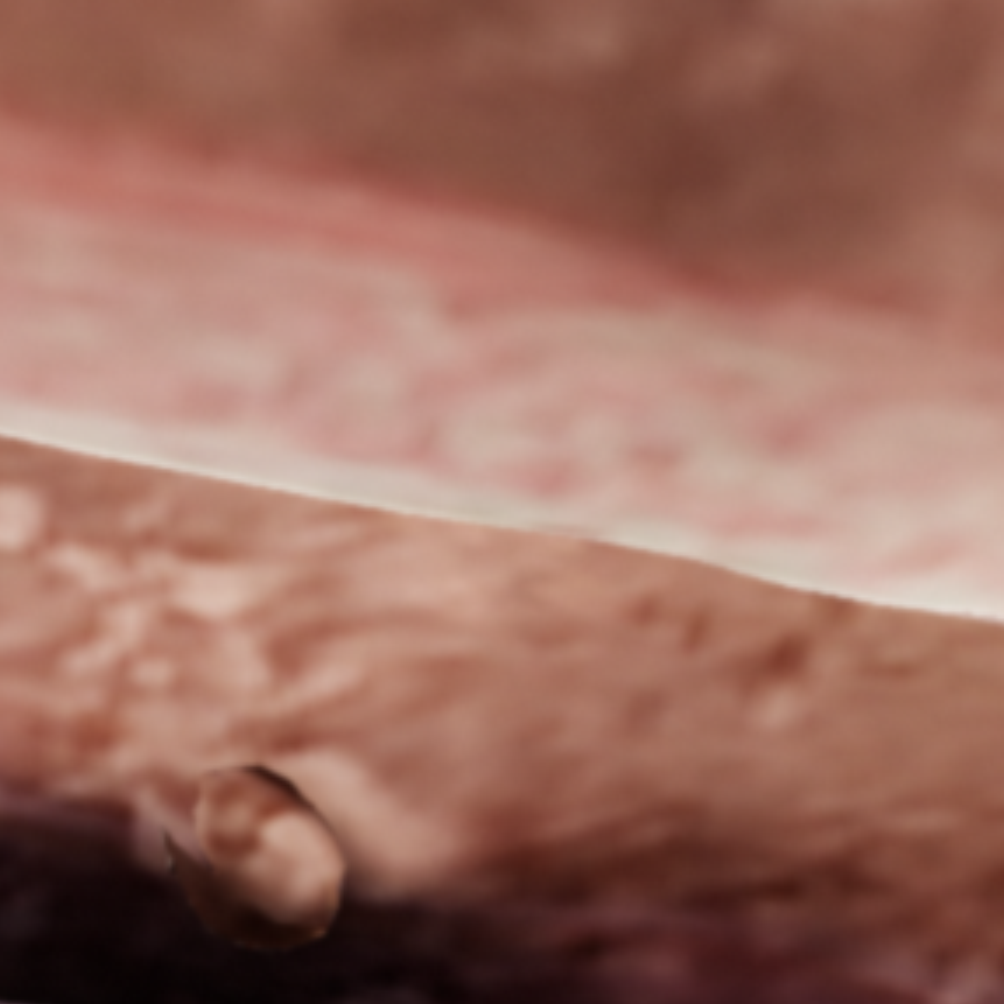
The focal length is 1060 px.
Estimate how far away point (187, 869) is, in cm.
14.8
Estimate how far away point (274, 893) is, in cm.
14.3
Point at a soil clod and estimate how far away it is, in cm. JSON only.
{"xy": [295, 876], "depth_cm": 14.3}
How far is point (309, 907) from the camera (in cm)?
14.4
